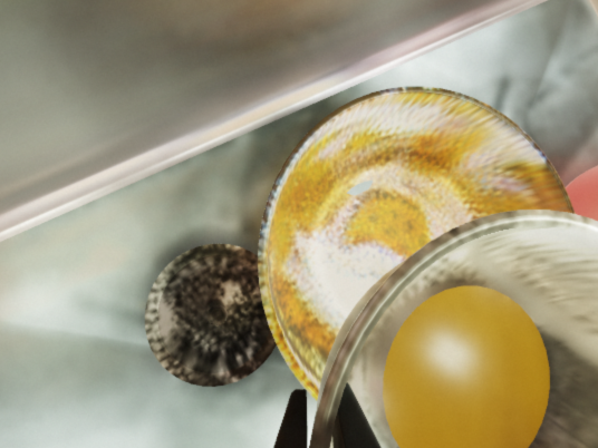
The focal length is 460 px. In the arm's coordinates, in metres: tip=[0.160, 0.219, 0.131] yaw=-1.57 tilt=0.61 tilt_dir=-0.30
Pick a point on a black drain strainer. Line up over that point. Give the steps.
Black drain strainer: at (219, 281)
Spot straight below the gripper: (253, 307)
Gap right in the picture: about -0.019 m
Gap up in the picture: about 0.015 m
Picture right, in the arm's axes = (cos(yaw), sin(yaw)) = (cos(-1.57), sin(-1.57)) = (0.001, -1.000)
Picture up, in the arm's axes = (-sin(yaw), cos(yaw)) = (1.000, 0.001)
Move = gap right * picture right + gap up * picture up = -0.019 * (0.001, -1.000) + 0.015 * (1.000, 0.001) = (0.015, 0.019) m
New position = tip + move = (0.160, 0.219) + (0.015, 0.019) = (0.175, 0.238) m
Distance to move = sqrt(0.015^2 + 0.019^2) = 0.024 m
Lined up already (within 0.02 m)? 0.024 >= 0.02, so no
